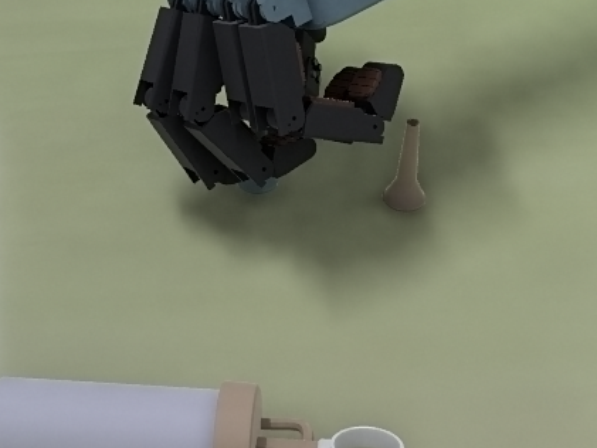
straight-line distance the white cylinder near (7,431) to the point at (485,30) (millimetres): 437
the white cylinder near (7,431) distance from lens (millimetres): 669
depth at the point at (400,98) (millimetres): 916
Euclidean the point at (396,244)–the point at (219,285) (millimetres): 97
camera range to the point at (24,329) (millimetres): 767
